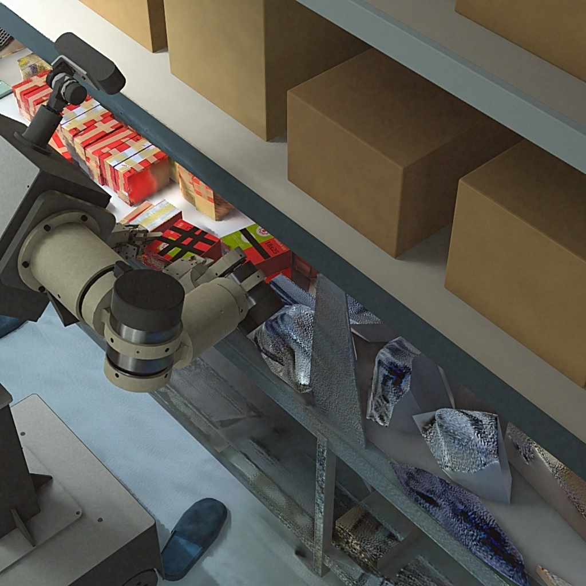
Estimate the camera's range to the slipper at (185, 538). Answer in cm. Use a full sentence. Measured from the camera, the slipper at (185, 538) is 267 cm away.
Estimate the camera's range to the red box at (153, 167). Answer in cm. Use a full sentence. Measured from the camera, the red box at (153, 167) is 266 cm away.
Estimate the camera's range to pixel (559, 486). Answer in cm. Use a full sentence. Measured from the camera, pixel (559, 486) is 201 cm away.
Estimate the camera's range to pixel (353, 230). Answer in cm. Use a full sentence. Measured from the camera, pixel (353, 230) is 188 cm away.
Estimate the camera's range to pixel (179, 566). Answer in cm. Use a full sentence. Measured from the camera, pixel (179, 566) is 261 cm away.
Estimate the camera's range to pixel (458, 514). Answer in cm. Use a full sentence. Measured from the camera, pixel (458, 514) is 200 cm away.
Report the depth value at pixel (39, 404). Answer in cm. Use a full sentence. Measured from the camera, pixel (39, 404) is 260 cm away.
